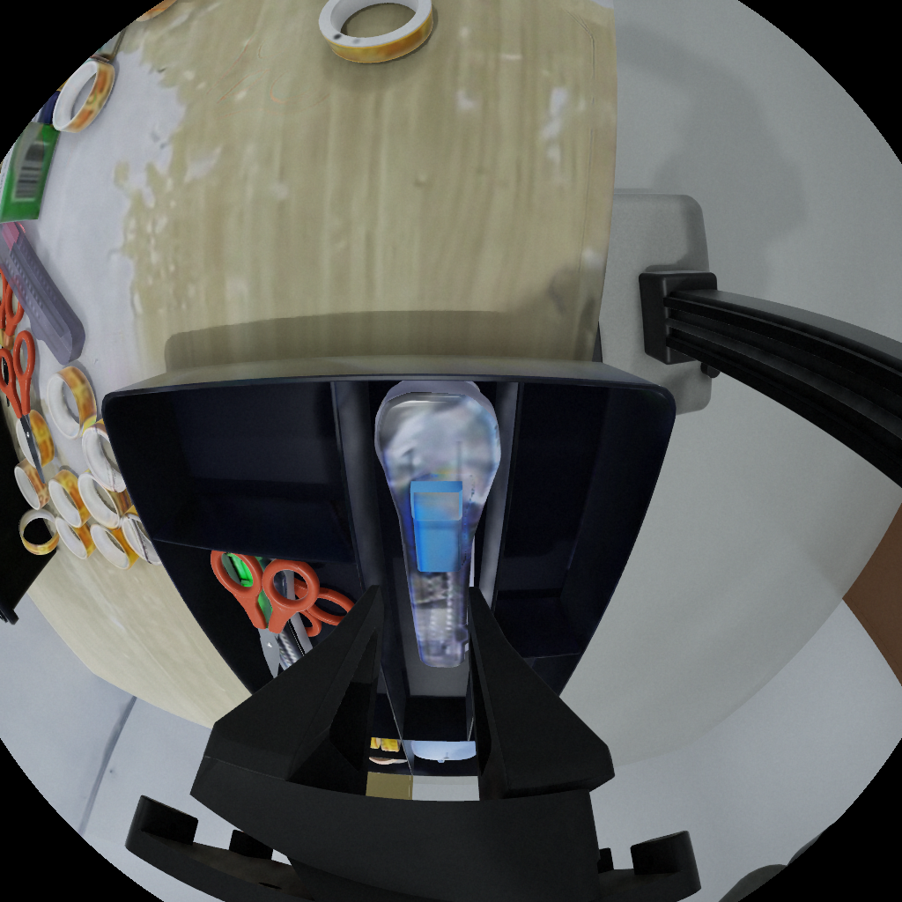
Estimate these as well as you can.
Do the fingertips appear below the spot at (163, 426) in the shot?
Yes.
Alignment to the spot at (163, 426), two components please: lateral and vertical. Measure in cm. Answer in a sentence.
10.6 centimeters left and 5.6 centimeters up should do it.
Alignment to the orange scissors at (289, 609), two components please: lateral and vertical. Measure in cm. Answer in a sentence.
6.1 centimeters left and 2.4 centimeters down should do it.
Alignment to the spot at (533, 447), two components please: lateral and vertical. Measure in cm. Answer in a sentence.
3.8 centimeters right and 4.3 centimeters up should do it.
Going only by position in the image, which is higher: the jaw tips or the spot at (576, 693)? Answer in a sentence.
The jaw tips are higher in the image.
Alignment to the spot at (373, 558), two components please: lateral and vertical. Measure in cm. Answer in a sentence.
2.0 centimeters left and 0.6 centimeters up should do it.
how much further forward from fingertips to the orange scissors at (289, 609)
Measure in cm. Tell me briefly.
0.7 centimeters or so.
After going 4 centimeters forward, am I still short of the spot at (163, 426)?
no
